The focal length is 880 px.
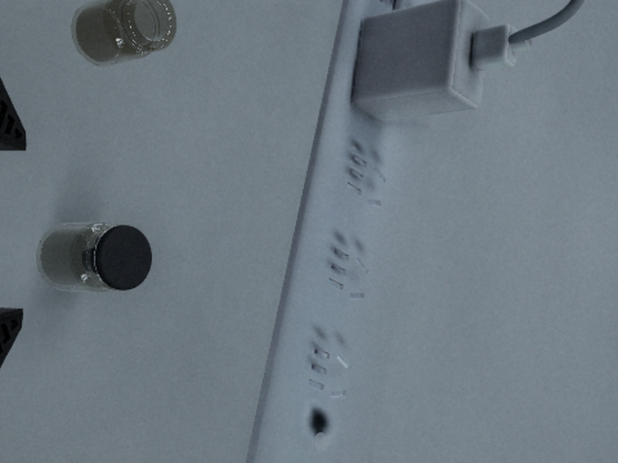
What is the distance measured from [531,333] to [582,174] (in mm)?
116

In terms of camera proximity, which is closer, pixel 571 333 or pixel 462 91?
pixel 462 91

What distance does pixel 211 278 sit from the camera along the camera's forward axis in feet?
1.058

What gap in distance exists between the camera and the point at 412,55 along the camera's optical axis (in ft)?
1.187

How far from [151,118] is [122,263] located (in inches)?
2.73

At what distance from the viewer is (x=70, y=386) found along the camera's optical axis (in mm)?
277

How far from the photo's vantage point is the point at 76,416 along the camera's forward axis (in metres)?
0.279

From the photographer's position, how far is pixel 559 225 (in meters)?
0.530

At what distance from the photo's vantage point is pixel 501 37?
0.345 metres

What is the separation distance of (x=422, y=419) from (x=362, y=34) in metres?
0.183

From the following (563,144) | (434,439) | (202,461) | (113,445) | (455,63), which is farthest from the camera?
(563,144)

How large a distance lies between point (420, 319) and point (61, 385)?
19.7 centimetres

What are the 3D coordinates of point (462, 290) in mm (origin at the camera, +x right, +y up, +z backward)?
(78, -30, -449)

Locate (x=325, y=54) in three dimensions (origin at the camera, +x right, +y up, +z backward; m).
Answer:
(0.007, 0.075, -0.372)

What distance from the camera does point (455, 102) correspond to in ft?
1.169

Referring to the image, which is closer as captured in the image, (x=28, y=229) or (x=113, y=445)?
(x=28, y=229)

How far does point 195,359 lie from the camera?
31.6 cm
